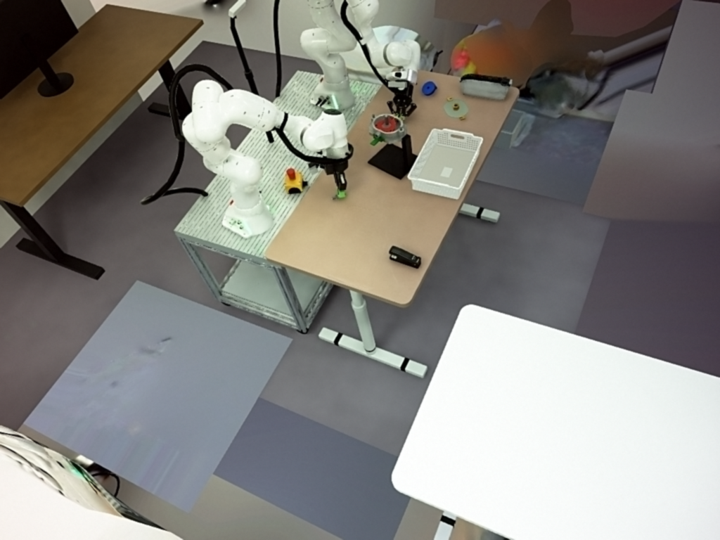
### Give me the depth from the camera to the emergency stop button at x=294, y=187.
The depth is 8.5 feet.

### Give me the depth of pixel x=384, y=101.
The depth is 8.9 feet.

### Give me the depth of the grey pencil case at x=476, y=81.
The depth is 8.6 feet.

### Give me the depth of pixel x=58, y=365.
The depth is 10.1 feet.

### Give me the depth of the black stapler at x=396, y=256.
The depth is 7.2 feet.

